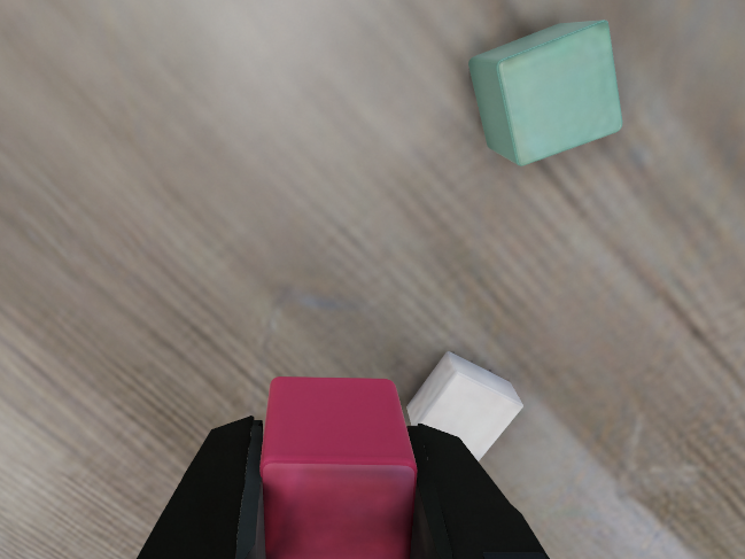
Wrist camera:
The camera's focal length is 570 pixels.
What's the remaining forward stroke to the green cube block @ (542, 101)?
Around 5.3 centimetres
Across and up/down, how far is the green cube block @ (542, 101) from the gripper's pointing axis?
Right 5.7 centimetres, up 7.4 centimetres
